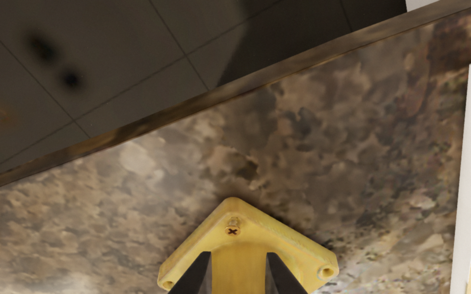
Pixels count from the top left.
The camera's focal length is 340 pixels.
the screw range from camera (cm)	13
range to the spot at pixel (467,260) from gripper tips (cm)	10
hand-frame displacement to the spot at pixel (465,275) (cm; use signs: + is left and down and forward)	[-10, 3, 3]
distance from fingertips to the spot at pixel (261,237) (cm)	3
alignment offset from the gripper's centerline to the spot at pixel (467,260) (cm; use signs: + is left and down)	[-10, 2]
